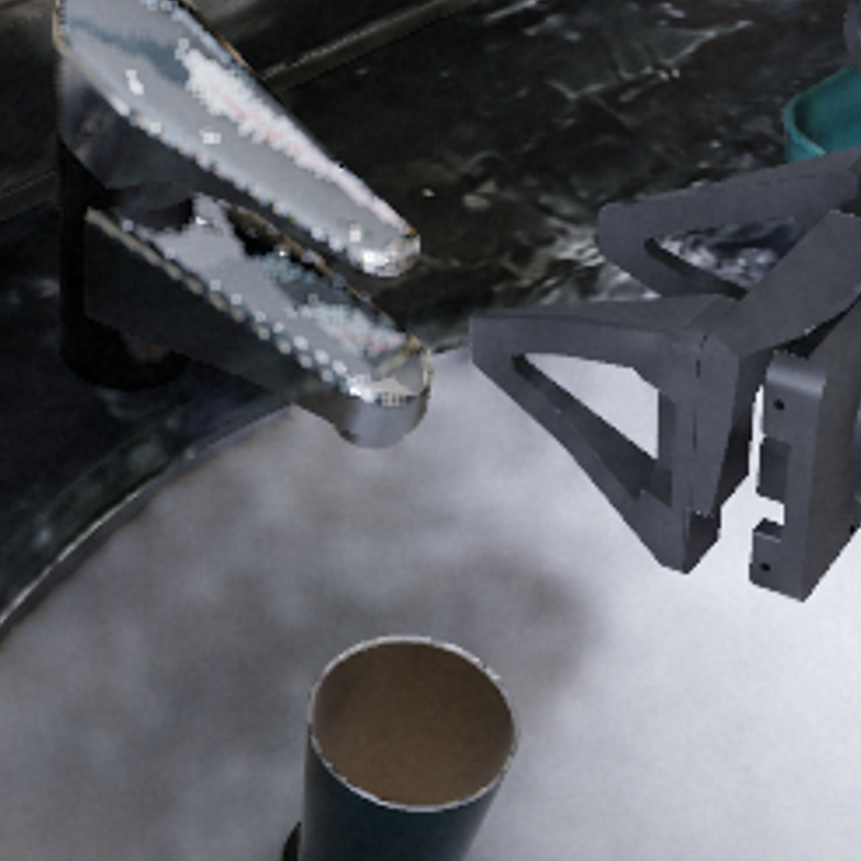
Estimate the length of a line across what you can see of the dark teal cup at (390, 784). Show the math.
Real size ≈ 6.8 cm
Opposite edges: (304, 779), (496, 792)
Size in pixels = √((496 − 304)² + (792 − 779)²) = 192 px
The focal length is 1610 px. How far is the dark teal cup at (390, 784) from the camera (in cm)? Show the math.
Distance = focal length × real size / size in pixels = 1610 × 6.8 / 192 = 57.0 cm
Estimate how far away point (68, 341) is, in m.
0.519
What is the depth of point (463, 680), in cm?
59.5
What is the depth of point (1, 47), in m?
0.524
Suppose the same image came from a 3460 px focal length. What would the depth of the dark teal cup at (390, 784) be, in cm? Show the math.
Distance = focal length × real size / size in pixels = 3460 × 6.8 / 192 = 122.5 cm
